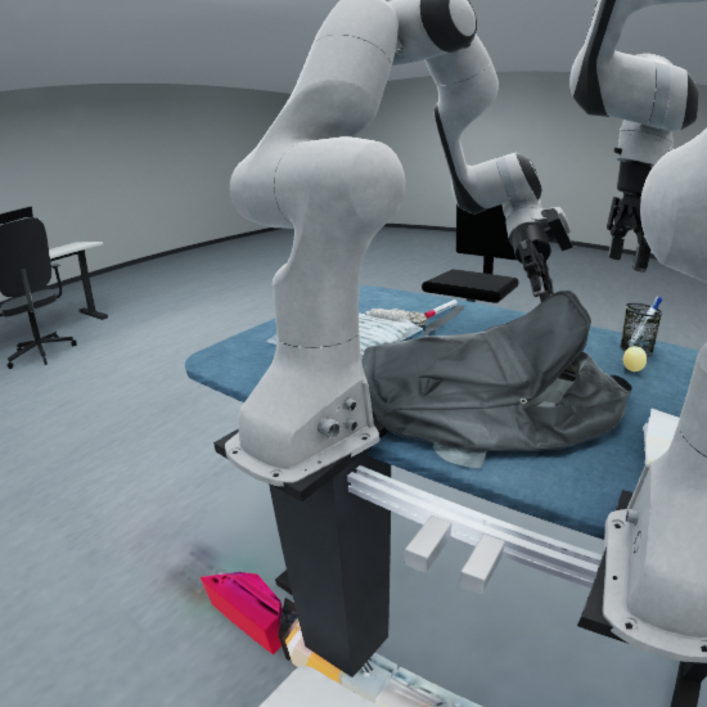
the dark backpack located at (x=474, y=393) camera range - 61.5 centimetres
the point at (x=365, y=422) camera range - 60.7 centimetres
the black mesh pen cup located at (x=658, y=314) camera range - 82.5 centimetres
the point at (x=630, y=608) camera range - 29.4 centimetres
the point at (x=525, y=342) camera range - 70.9 centimetres
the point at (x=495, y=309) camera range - 115.1 centimetres
